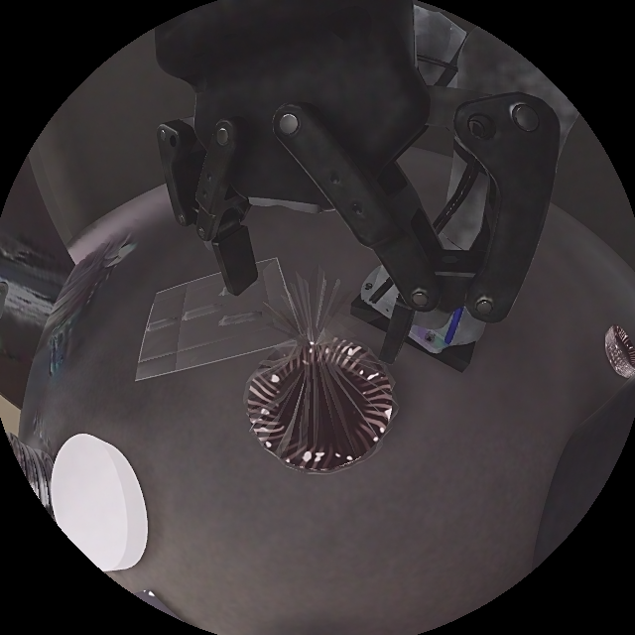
Query: Straight-line distance, the white disc at x=108, y=468 to the surface at x=236, y=279 in mm? Reply in plain English.
Result: That's roughly 318 mm.
Query: What is the true 3D distance from the surface at x=214, y=191 to the surface at x=444, y=234 in mm? Reply in plain English.
Result: I'd say 262 mm.
Query: In this picture, how far from the camera is the white disc at x=108, y=468 in mm? Reply in plain English.
Result: Looks like 162 mm.
Query: the surface at x=236, y=279 further than 270 mm from cam
(yes/no)
Result: no
Query: I'd like the distance from the camera to the surface at x=239, y=249. Give it in mm. Reply in plain English.
Result: Estimated at 117 mm.
Query: Is it the surface at x=214, y=191 or the surface at x=468, y=214 that's closer to the camera? Reply in plain English.
Result: The surface at x=214, y=191 is closer to the camera.
